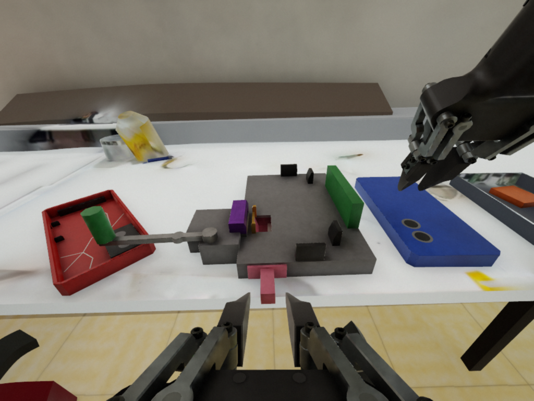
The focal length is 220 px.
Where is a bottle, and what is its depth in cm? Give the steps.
Position in the image: (141, 136)
Edges: (127, 146), (155, 129)
Span in pixels = sqrt((155 - 127)^2 + (146 - 129)^2) = 33 px
True span: about 6.7 cm
Distance from the camera = focal length * true span / span in pixels = 220 * 6.7 / 33 = 44.7 cm
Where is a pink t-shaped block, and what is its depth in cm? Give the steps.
Position in the image: (256, 272)
Edges: (266, 265), (268, 303)
Span in pixels = sqrt((268 - 266)^2 + (303 - 265)^2) = 38 px
True span: about 3.2 cm
Distance from the camera = focal length * true span / span in pixels = 220 * 3.2 / 38 = 18.5 cm
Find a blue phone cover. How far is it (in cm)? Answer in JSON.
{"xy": [417, 239], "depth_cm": 22.8}
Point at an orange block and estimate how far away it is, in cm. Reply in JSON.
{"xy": [520, 199], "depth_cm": 29.9}
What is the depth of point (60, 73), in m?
0.62
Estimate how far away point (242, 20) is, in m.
0.57
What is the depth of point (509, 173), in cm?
34.4
